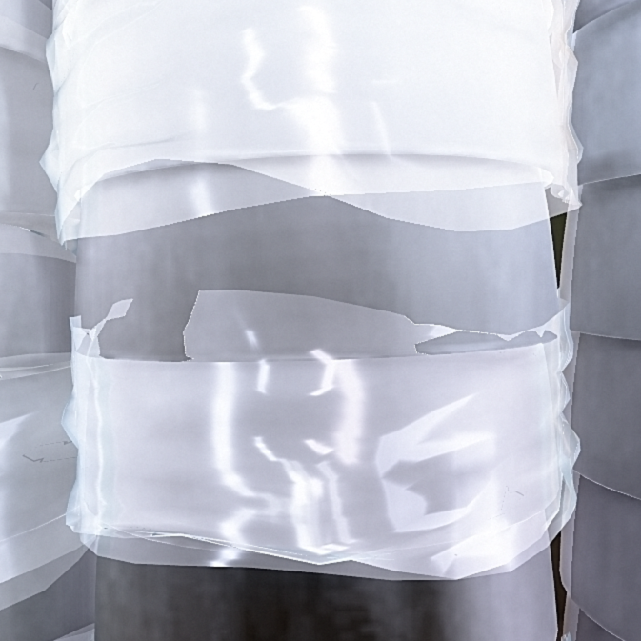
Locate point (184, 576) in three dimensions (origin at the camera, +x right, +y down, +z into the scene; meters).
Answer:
(-0.027, 0.051, 0.144)

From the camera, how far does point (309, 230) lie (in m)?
0.129

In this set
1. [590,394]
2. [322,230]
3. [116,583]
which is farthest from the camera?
[590,394]

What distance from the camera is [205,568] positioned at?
142 millimetres

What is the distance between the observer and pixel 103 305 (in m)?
0.146

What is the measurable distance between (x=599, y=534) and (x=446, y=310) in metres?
0.087

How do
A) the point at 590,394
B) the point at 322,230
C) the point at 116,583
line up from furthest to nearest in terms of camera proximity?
the point at 590,394
the point at 116,583
the point at 322,230

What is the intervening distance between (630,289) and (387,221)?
0.067 metres

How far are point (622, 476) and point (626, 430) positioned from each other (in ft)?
0.035

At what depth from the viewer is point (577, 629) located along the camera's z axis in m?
0.198

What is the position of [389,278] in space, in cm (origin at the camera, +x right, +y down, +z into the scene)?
(1.2, -0.7, 13.0)

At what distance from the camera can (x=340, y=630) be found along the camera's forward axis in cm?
13.7

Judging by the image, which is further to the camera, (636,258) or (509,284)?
(636,258)

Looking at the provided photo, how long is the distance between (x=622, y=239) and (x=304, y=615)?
0.350 ft

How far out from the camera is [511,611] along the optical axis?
0.151m

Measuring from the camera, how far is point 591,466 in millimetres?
181

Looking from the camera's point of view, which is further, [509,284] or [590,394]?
[590,394]

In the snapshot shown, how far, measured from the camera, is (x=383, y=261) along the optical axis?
0.130 m

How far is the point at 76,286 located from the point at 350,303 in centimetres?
7.0

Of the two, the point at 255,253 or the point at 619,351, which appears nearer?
the point at 255,253

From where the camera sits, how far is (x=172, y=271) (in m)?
0.134

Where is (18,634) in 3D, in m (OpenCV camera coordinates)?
(-0.069, 0.071, 0.165)
